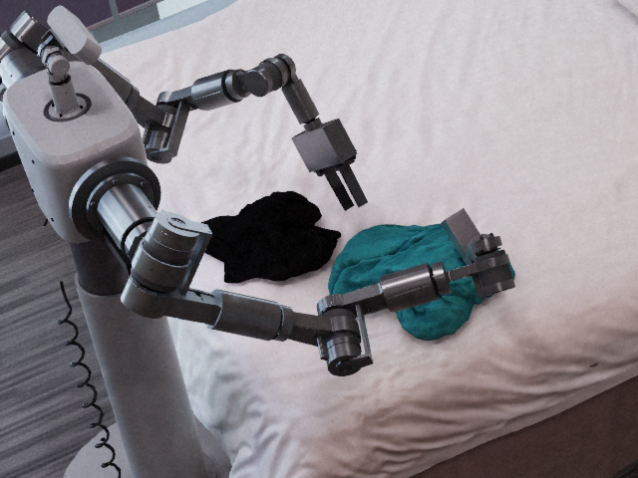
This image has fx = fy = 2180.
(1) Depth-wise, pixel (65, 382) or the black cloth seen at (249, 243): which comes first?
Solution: The black cloth seen at (249, 243).
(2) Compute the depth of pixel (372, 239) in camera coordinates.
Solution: 4.59 m.
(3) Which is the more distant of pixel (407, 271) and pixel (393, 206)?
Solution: Pixel (393, 206).
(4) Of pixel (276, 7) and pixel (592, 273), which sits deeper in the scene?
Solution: Pixel (276, 7).
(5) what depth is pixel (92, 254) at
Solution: 4.21 m.
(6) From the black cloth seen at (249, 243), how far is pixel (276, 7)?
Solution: 0.94 m.
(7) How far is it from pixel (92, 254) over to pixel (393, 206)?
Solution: 0.78 m.
